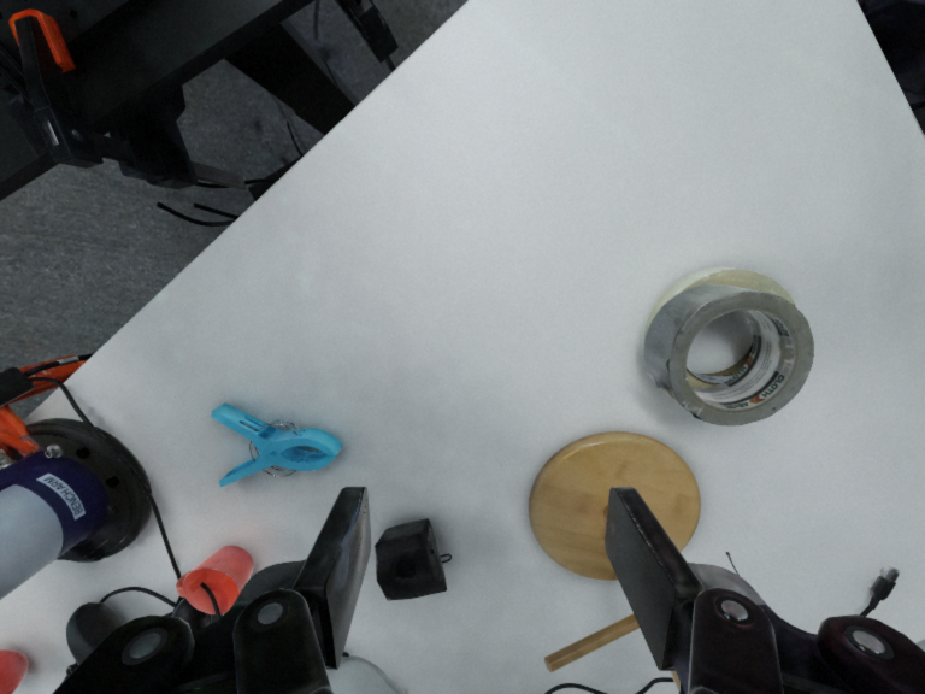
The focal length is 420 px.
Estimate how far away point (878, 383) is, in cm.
37.8
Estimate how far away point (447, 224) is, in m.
0.361
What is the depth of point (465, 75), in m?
0.331
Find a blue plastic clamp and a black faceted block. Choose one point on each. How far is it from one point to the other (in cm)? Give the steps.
Blue plastic clamp: pixel (269, 448), depth ≈ 39.7 cm
Black faceted block: pixel (405, 575), depth ≈ 39.3 cm
Offset in the image plane ≈ 17.5 cm
Depth offset = 39.7 − 39.3 = 0.4 cm
Straight-line distance = √(offset in the image plane² + depth offset²) = √(17.5² + 0.4²) = 17.5 cm
